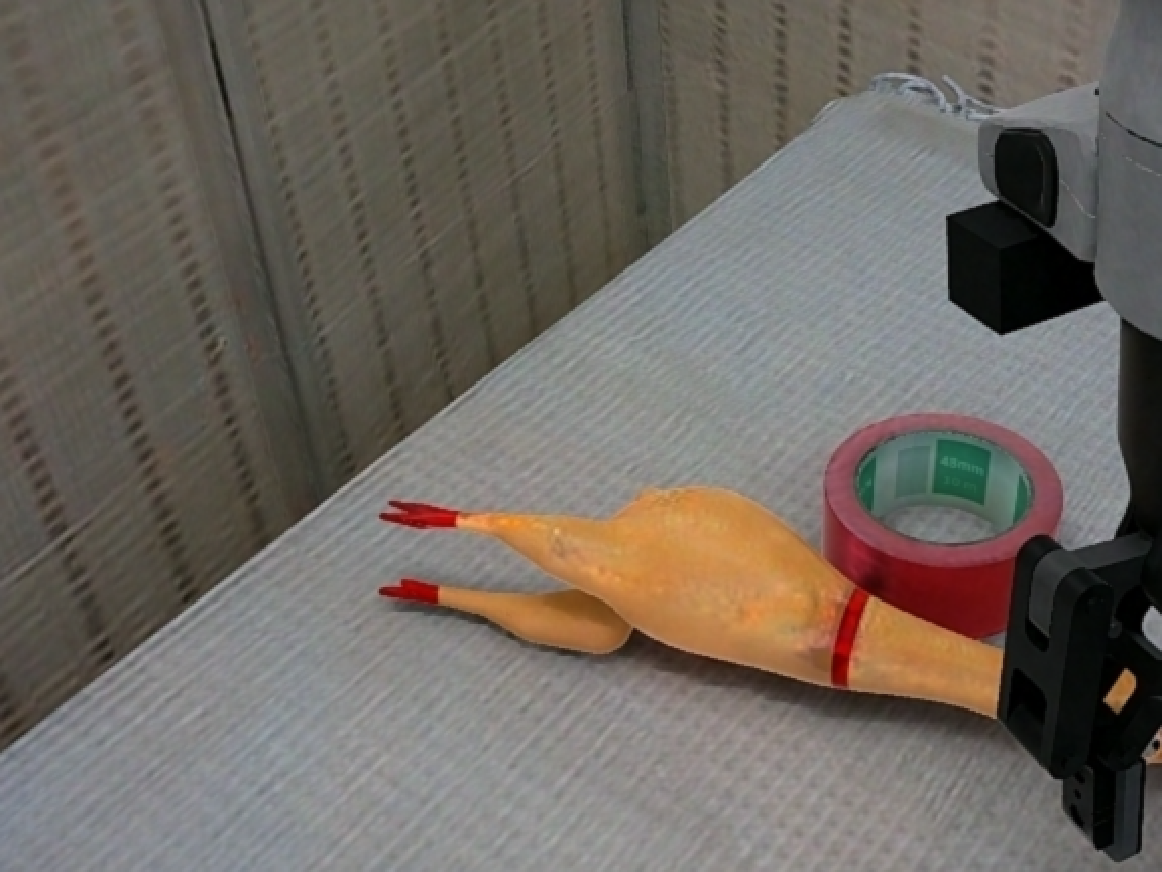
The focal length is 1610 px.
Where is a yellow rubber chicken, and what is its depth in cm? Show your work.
Location: (715, 578)
Endpoints: (682, 649), (708, 488)
Size in the image = sqrt((708 - 682)^2 + (649 - 488)^2) = 163 px
Real size: about 6.5 cm
Depth = focal length * real size / size in the image = 1610 * 6.5 / 163 = 64.2 cm
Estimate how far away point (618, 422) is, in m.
0.791
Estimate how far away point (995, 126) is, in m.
0.414
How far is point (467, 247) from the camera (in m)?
1.153
